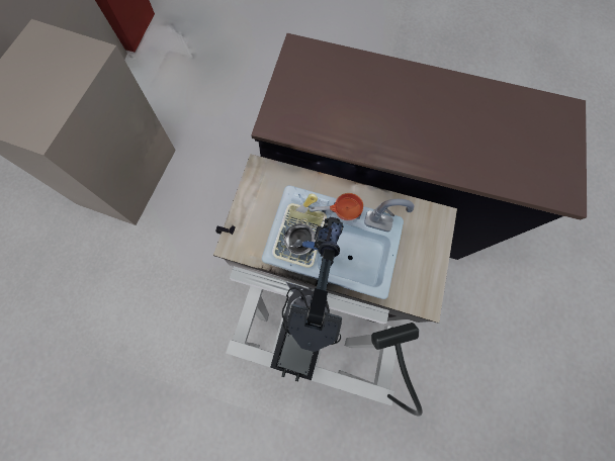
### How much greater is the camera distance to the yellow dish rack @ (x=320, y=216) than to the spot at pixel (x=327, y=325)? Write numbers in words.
Seventeen inches

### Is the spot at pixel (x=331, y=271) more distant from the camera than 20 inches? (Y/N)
Y

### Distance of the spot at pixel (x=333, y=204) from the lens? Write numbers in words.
Forty-two inches

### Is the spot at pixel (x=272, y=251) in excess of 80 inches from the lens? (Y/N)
N

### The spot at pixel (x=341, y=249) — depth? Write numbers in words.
Forty-three inches

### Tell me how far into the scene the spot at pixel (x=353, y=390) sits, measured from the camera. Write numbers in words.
Thirty-seven inches

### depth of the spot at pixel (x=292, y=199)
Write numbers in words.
Forty-one inches

